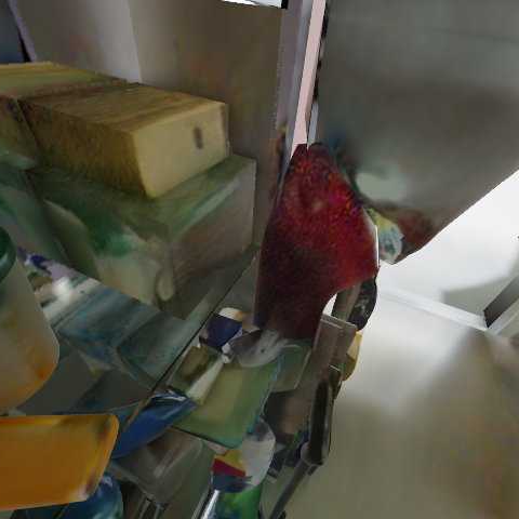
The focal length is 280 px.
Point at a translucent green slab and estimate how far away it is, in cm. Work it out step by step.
Pixel: (258, 410)
Endpoints: (248, 434), (283, 357)
Span in the image = sqrt((283 - 248)^2 + (434 - 357)^2) = 85 px
Physical span: about 11.1 cm
Distance = focal length * physical span / span in the image = 280 * 11.1 / 85 = 36.6 cm
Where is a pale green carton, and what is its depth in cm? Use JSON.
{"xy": [149, 247], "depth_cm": 23.1}
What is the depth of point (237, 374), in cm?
38.2
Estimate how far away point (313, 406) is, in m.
0.391
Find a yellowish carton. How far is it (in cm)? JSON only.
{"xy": [164, 137], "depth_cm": 21.7}
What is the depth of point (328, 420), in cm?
37.7
